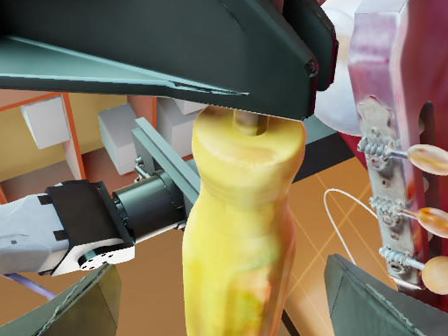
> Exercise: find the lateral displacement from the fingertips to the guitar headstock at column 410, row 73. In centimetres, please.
7.8 cm to the right
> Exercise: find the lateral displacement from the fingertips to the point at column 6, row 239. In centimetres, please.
18.9 cm to the left
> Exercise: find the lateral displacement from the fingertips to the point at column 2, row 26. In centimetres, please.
4.5 cm to the left
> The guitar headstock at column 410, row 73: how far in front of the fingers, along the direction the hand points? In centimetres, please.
about 8.6 cm
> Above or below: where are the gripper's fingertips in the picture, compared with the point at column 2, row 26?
below
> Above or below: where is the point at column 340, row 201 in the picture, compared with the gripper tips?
above
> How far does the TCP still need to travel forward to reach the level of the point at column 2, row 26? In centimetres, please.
about 2.0 cm
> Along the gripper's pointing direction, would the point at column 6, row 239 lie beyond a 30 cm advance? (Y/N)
N
